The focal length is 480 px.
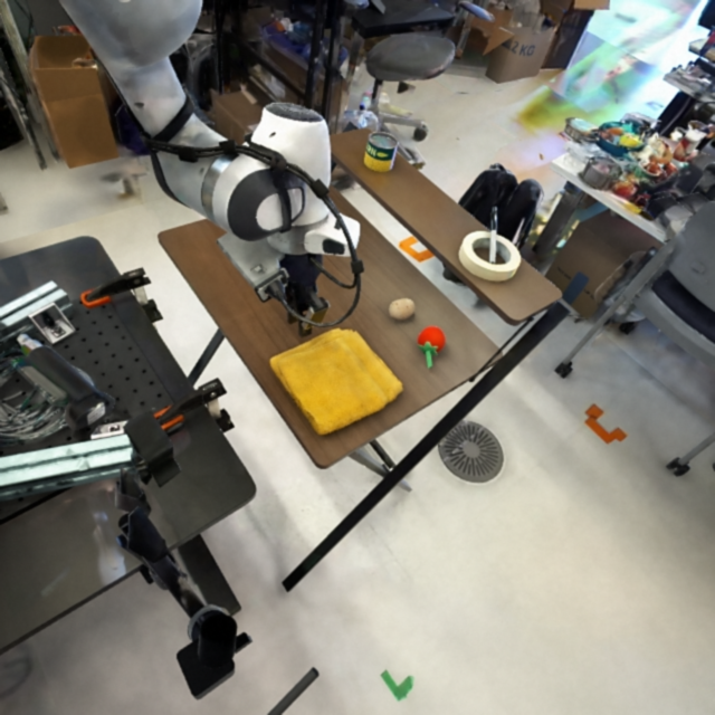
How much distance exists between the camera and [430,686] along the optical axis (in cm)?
121.6

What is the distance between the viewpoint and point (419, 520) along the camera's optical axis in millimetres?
1465

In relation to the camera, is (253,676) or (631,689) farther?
(631,689)

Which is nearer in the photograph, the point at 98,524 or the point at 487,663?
the point at 98,524

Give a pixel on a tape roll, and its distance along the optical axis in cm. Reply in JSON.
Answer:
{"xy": [504, 273], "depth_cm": 87.9}

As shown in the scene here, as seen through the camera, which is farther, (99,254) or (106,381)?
(99,254)

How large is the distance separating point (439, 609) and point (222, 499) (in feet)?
3.090

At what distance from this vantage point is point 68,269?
32.74 inches

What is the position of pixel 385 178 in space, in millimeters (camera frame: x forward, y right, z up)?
(1040, 62, 389)

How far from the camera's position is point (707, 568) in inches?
59.98

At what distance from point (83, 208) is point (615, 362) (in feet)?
7.605

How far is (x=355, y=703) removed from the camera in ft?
3.840

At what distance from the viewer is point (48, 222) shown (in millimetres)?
1941

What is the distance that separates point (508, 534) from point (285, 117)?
1.363 metres

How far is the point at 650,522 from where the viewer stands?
62.44 inches

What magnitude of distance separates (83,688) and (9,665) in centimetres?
18.0

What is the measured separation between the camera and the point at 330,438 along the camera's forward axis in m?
0.792

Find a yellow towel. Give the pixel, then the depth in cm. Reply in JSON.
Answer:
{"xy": [340, 359], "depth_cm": 86.8}

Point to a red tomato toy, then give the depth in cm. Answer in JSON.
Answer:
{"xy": [434, 345], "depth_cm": 89.8}

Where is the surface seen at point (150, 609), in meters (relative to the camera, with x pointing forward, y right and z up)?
(1.216, -0.526, -0.639)

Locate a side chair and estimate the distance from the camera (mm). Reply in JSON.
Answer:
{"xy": [680, 316], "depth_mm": 1521}
